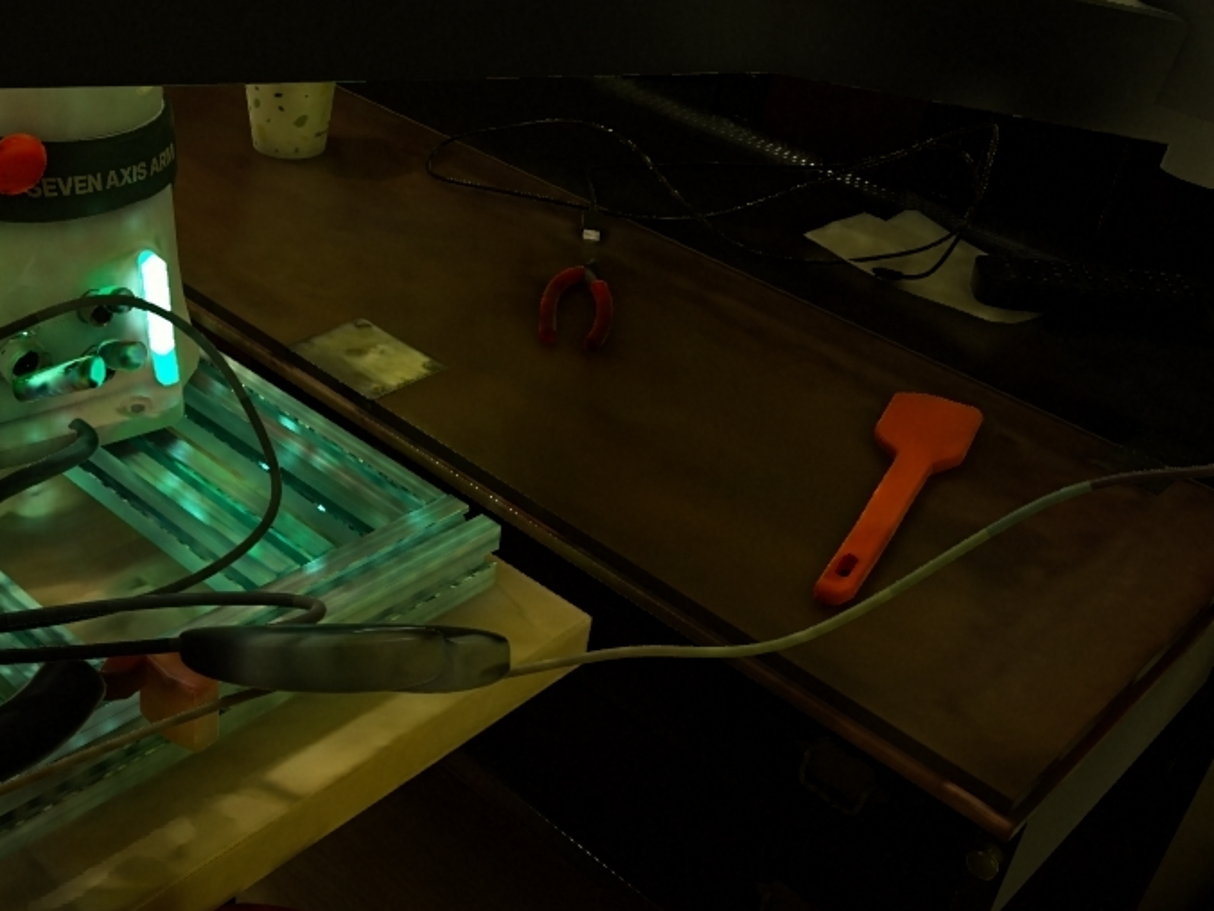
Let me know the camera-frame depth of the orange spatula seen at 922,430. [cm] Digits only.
87.6
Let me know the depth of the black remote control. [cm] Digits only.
103.6
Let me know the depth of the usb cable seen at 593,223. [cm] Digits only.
108.4
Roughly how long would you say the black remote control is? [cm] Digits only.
16.4
